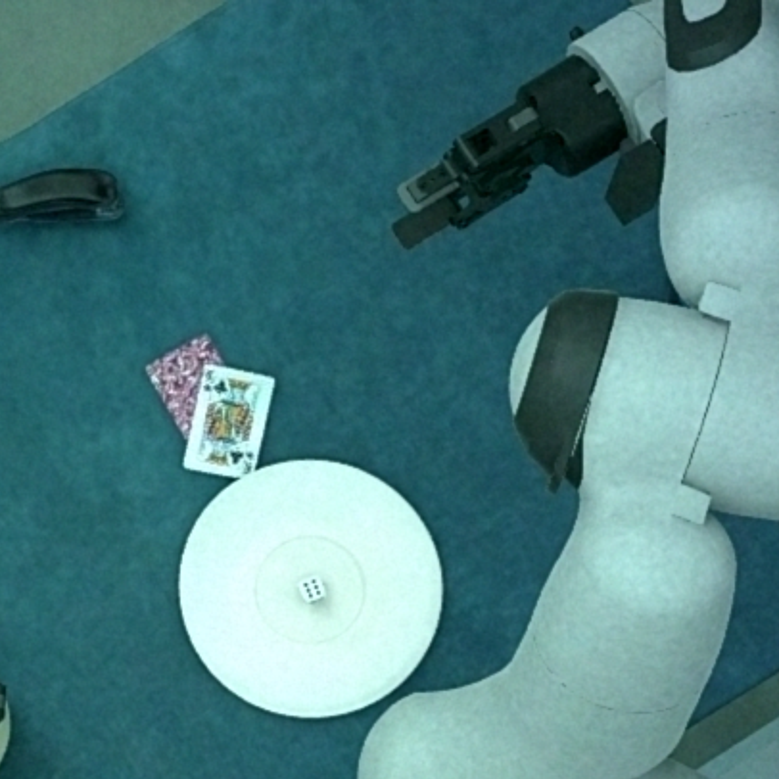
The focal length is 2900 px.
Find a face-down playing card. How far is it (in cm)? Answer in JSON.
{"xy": [181, 396], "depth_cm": 231.6}
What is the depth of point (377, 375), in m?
2.306
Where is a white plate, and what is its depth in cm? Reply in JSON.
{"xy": [321, 643], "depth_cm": 226.6}
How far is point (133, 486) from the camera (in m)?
2.310
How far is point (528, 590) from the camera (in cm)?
226.5
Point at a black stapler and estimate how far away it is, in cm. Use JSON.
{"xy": [102, 192], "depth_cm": 230.2}
